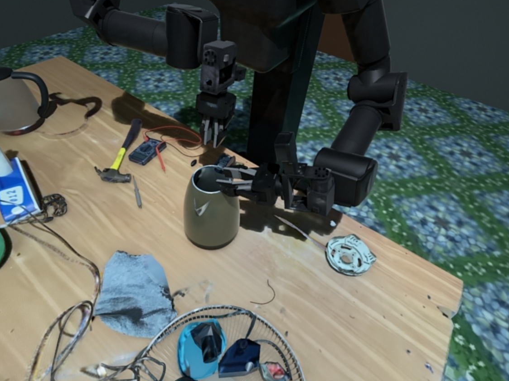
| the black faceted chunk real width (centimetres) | 4.9 |
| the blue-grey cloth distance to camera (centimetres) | 69.7 |
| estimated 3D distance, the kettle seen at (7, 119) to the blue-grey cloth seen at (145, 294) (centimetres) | 79.9 |
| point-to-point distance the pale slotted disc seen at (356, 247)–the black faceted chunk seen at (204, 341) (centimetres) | 45.4 |
